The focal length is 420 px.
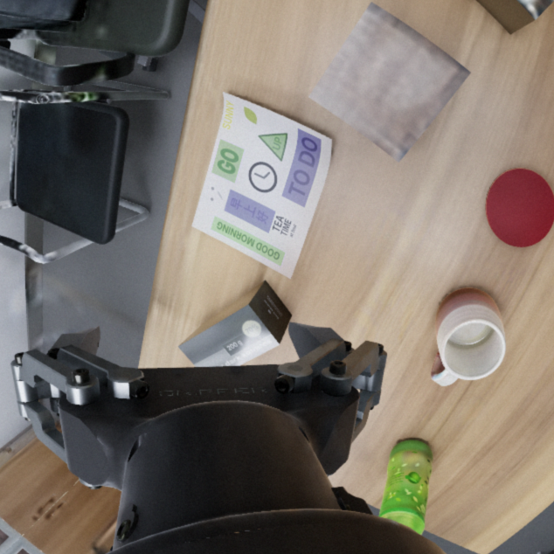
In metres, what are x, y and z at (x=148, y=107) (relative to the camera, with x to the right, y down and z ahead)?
(-0.419, -0.597, 1.318)

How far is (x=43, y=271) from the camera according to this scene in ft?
5.834

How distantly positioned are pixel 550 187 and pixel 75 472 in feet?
1.634

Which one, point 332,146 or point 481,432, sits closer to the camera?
point 332,146

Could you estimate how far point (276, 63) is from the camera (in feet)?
1.445

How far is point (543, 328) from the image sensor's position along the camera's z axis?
1.475 feet

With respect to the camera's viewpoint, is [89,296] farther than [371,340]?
Yes

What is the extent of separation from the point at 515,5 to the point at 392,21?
0.450 ft

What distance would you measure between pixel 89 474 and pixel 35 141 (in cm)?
123.2

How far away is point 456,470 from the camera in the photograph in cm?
55.7

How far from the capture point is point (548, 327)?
0.447m

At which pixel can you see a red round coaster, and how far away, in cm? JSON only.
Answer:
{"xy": [522, 206], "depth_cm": 41.2}

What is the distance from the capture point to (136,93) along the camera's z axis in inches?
42.62

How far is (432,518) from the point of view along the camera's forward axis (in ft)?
1.981

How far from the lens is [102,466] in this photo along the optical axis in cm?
9.7

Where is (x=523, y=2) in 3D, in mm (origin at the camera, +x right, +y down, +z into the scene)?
(228, -232, 266)

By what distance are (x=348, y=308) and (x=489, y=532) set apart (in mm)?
493

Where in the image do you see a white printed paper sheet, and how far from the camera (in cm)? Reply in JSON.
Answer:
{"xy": [252, 204], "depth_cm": 51.4}

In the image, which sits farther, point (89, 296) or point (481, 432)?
point (89, 296)
